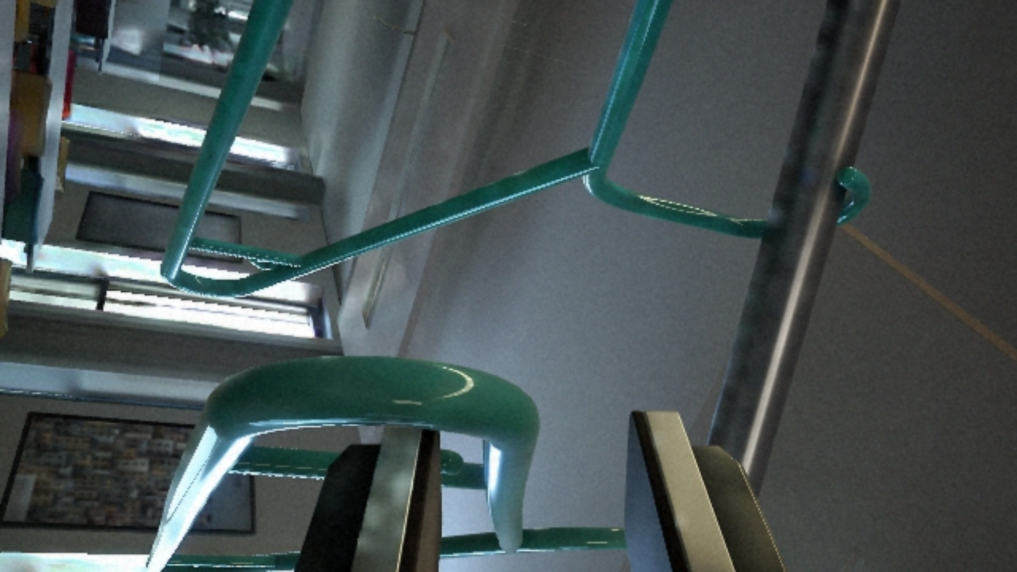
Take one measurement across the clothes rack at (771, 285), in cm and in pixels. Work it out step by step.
Physical span ≈ 2.4 cm
Edge pixels: (764, 231), (829, 249)
Apparent span = √((829 − 764)² + (249 − 231)²) = 67 px
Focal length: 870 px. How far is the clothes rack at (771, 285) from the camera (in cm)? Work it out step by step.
Depth = focal length × physical span ÷ apparent span = 870 × 2.4 ÷ 67 = 31.2 cm
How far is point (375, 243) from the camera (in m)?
0.364
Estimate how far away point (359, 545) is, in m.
0.093
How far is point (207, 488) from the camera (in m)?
0.157
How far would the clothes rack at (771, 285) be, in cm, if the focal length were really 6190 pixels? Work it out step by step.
Depth = focal length × physical span ÷ apparent span = 6190 × 2.4 ÷ 67 = 221.7 cm
